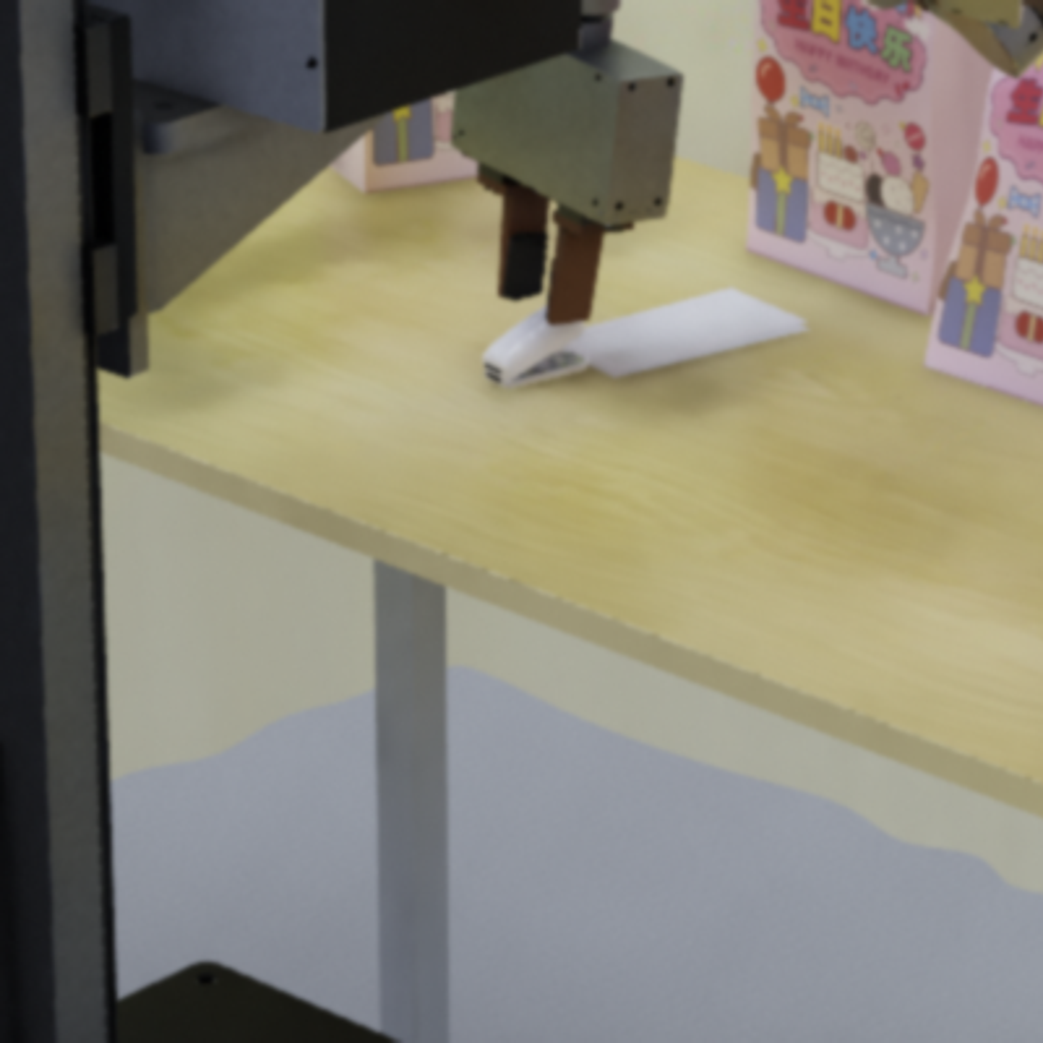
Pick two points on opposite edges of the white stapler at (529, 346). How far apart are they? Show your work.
True size: about 5.9 cm
Opposite edges: (482, 358), (583, 333)
Size in pixels = sqrt((583 - 482)^2 + (358 - 333)^2) = 104 px
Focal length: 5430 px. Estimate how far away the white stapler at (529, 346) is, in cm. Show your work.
Distance = focal length * true size / size in pixels = 5430 * 5.9 / 104 = 308.0 cm
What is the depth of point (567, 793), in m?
4.25
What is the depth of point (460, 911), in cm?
405.8
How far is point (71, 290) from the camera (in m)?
2.50
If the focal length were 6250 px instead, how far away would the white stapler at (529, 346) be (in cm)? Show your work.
Distance = focal length * true size / size in pixels = 6250 * 5.9 / 104 = 354.6 cm
